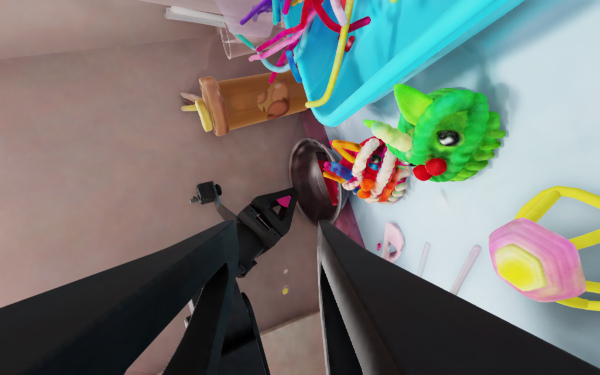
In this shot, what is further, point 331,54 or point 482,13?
point 331,54

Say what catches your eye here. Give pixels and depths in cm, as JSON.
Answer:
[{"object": "yellow pipe cleaner", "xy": [324, 100], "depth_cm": 30.4}]

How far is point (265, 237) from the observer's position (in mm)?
393

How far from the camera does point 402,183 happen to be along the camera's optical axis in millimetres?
312

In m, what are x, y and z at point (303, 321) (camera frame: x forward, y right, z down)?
(0.523, 0.007, 0.241)

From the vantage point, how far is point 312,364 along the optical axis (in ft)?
1.725

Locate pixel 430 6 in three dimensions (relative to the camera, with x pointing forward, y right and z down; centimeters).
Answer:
(22.4, 10.1, -14.0)

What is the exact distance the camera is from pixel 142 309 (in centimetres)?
4.2

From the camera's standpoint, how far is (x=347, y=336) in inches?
2.86

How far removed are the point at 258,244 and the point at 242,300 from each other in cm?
7.7

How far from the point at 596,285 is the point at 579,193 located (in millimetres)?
50

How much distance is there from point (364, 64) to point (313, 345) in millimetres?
474

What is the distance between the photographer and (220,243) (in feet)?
0.247

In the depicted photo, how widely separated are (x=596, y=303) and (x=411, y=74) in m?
0.199

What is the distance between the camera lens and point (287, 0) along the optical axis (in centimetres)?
29.9

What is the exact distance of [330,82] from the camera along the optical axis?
288 mm

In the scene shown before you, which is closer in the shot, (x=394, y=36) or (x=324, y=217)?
(x=394, y=36)

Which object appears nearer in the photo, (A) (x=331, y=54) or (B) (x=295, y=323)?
(A) (x=331, y=54)
